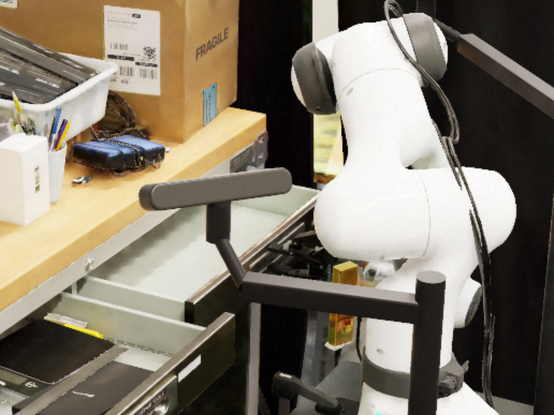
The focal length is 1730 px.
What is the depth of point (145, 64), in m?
2.999
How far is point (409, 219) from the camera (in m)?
2.098
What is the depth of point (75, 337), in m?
2.611
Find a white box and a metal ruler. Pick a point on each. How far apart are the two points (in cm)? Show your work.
White box: at (24, 175), depth ≈ 264.8 cm
Metal ruler: at (54, 397), depth ≈ 241.6 cm
Difference across the image ≈ 31.9 cm
Depth difference = 264.8 - 241.6 = 23.2 cm
Straight-line distance = √(difference across the image² + depth difference²) = √(31.9² + 23.2²) = 39.4 cm
